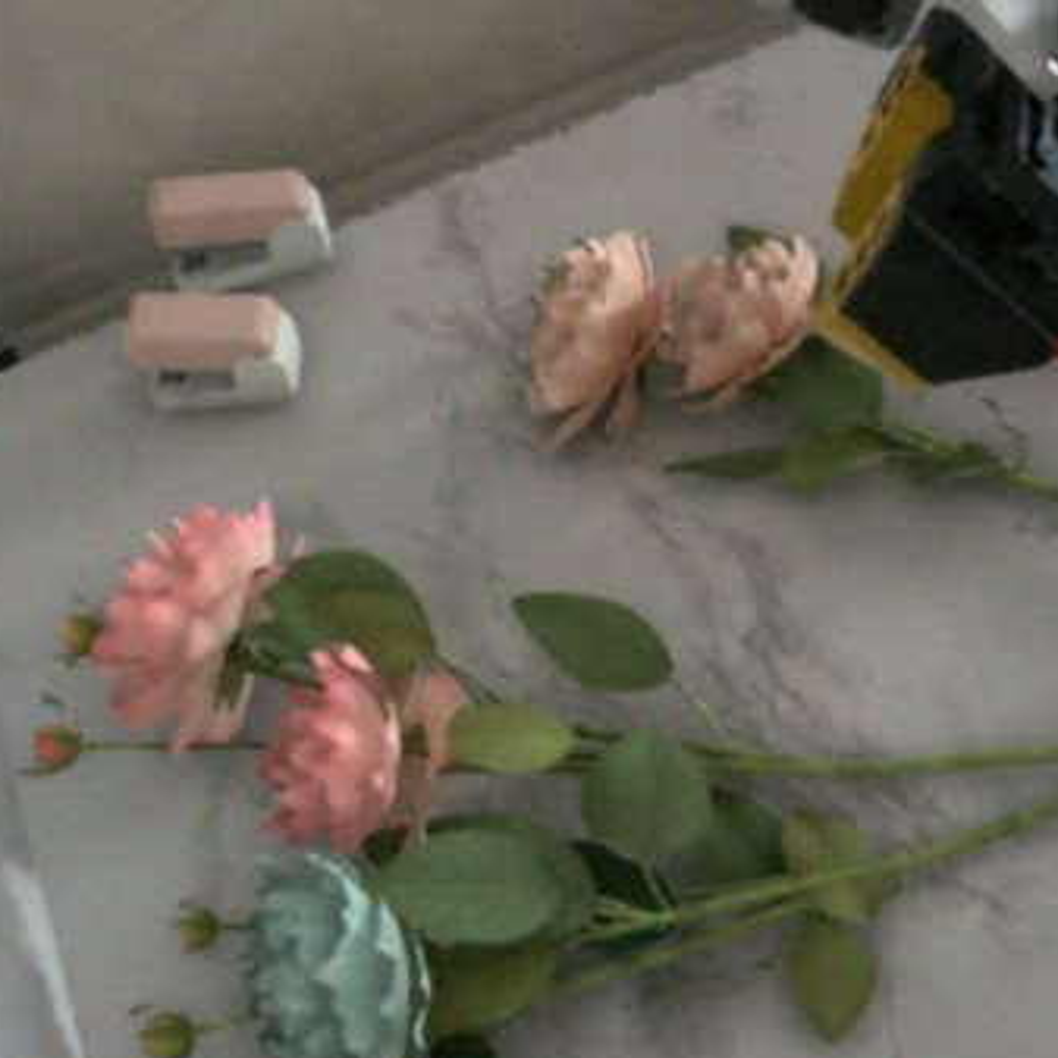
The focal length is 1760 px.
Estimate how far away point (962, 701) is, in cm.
55.8
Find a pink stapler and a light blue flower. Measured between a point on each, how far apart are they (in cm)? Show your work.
Pink stapler: at (265, 218), depth ≈ 69.1 cm
Light blue flower: at (397, 1018), depth ≈ 47.0 cm
Gap across the image ≈ 27.3 cm
Depth gap = 69.1 − 47.0 = 22.1 cm
Total distance = √(gap across the image² + depth gap²) = √(27.3² + 22.1²) = 35.1 cm
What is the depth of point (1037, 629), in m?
0.568
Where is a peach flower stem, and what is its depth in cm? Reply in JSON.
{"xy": [572, 337], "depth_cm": 60.8}
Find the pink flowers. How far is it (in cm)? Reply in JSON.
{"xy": [350, 714], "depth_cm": 49.8}
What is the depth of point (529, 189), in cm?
72.0
